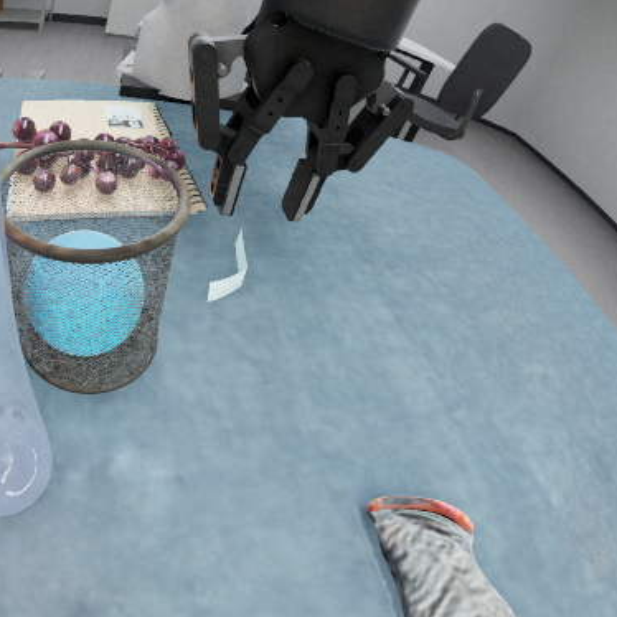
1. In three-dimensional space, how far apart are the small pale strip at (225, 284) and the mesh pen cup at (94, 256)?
14.1 cm
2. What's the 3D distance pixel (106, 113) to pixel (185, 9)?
15.4 cm
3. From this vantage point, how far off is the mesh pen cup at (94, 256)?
13.5 cm
